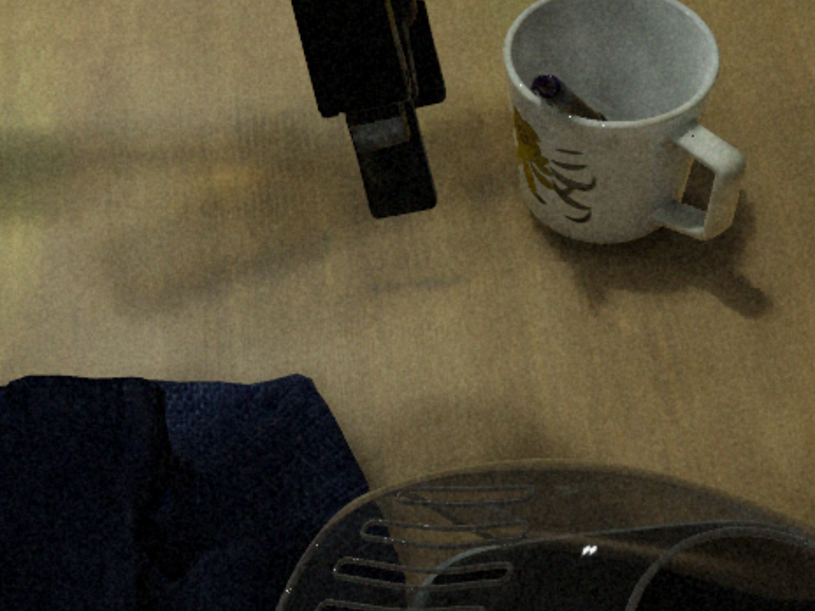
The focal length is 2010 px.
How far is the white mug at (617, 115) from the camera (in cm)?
90.3
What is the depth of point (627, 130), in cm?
85.6
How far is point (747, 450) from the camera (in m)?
0.850
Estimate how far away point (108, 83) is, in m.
0.994
